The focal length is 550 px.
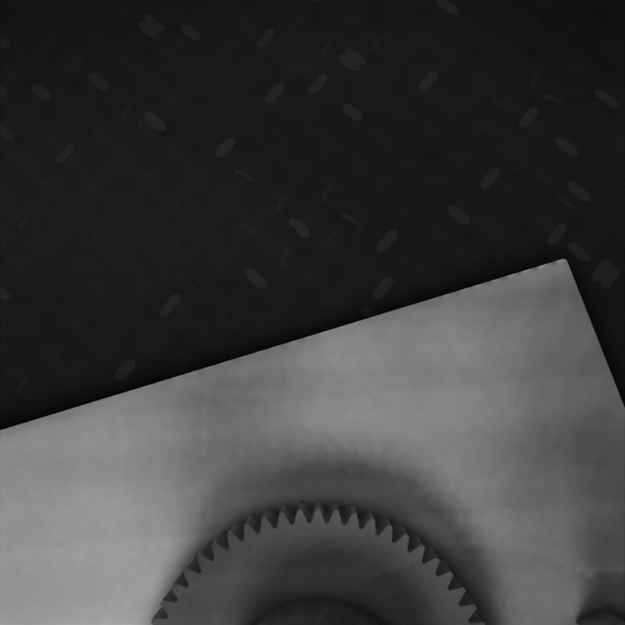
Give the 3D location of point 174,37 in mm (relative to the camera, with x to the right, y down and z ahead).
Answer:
(-33, -65, 129)

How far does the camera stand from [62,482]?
0.356 feet

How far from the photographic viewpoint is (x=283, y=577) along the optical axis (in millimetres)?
95

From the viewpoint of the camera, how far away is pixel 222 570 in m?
0.096

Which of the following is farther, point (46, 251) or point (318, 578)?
point (46, 251)

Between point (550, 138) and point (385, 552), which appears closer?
point (385, 552)

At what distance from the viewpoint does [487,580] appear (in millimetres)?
104

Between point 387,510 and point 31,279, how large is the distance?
0.299ft

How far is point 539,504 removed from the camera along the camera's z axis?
0.106 metres

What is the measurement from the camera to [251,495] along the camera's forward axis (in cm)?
10.7

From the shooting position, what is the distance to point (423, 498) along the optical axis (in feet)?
0.350

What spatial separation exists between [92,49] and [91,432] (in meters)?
0.089

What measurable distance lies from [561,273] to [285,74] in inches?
2.99

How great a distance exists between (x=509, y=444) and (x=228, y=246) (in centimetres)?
7.2

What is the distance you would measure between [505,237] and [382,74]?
0.047 m

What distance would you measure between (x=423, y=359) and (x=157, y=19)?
0.100 metres

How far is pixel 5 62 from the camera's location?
0.129m

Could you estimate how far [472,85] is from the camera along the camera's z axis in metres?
0.126

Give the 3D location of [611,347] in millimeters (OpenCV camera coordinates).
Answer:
(64, 7, 116)

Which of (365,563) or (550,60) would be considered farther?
(550,60)

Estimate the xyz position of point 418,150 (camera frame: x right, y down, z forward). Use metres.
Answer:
(0.024, -0.037, 0.124)
